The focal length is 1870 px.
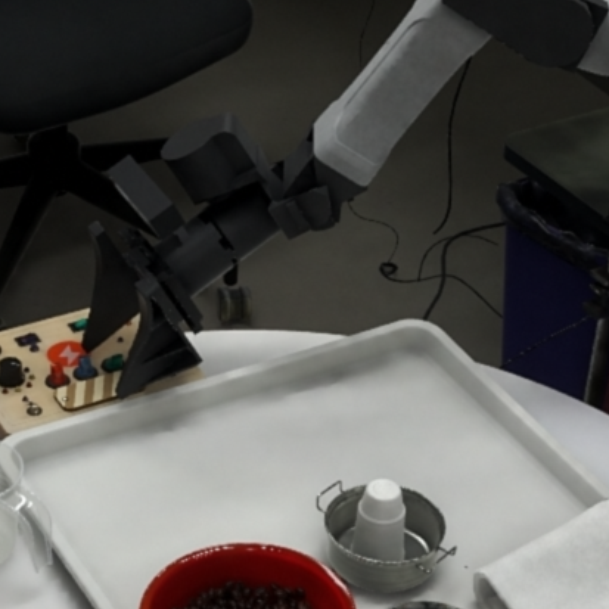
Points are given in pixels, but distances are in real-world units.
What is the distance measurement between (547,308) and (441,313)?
42.7cm

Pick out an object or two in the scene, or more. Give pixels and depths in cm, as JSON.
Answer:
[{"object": "small steel pot", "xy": [416, 519], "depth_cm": 156.2}]

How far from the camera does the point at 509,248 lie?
2.77m

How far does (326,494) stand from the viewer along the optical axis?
1.60m

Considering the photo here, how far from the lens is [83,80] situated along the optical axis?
286.0 cm

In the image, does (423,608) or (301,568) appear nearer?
(423,608)

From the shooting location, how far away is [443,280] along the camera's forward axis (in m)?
3.24

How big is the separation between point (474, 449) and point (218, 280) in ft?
5.19

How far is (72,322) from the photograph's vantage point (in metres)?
1.75

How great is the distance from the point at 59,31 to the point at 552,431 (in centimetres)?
146.9

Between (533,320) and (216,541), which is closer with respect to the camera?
(216,541)

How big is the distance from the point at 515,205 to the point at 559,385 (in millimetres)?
291

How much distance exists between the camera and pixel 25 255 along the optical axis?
324.5 centimetres

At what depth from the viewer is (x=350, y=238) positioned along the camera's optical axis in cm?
335.4

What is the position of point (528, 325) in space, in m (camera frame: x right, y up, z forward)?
(0.336, -0.031, 2.809)

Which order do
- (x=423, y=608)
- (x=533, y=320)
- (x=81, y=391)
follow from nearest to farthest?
(x=423, y=608)
(x=81, y=391)
(x=533, y=320)

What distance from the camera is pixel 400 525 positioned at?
1508 mm

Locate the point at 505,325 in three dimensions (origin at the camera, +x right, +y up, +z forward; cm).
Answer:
(30.5, -3.1, 285.6)
